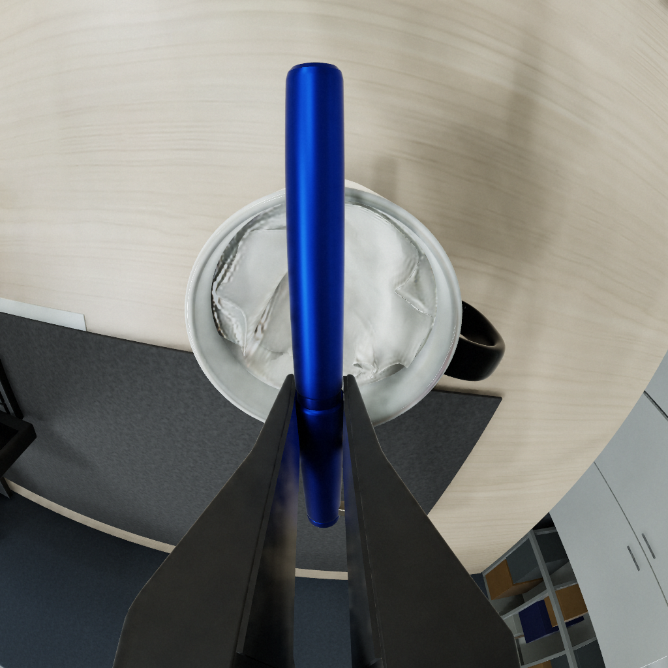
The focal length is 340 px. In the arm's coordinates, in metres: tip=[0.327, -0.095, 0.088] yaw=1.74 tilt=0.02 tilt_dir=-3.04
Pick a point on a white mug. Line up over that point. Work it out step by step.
White mug: pixel (424, 375)
Going straight down, the gripper lands at: (326, 309)
Error right in the image ≈ 0.033 m
Error up in the image ≈ -0.005 m
Image right, in the arm's axes = (cos(yaw), sin(yaw)) = (cos(1.74), sin(1.74)) = (-0.168, 0.986)
Image up, in the arm's axes = (-sin(yaw), cos(yaw)) = (-0.986, -0.168)
Move = error right * image right + error up * image up = 0.033 * (-0.168, 0.986) + (-0.005) * (-0.986, -0.168) = (-0.001, 0.033) m
New position = tip + move = (0.327, -0.095) + (-0.001, 0.033) = (0.326, -0.062) m
Distance to move = sqrt((-0.001)^2 + 0.033^2) = 0.033 m
Lined up already (within 0.02 m)? 0.033 >= 0.02, so no
